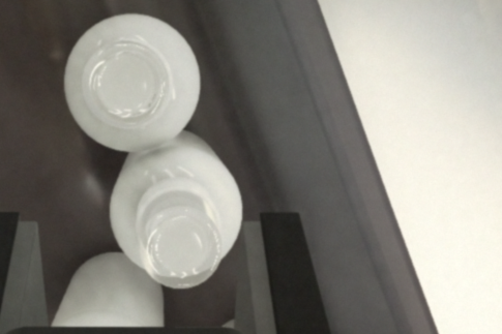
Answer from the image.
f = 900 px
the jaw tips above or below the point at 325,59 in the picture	below
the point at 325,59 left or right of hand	right
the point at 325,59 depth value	0.27 metres
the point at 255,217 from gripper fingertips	0.21 metres
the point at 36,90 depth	0.35 metres
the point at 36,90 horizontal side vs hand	left
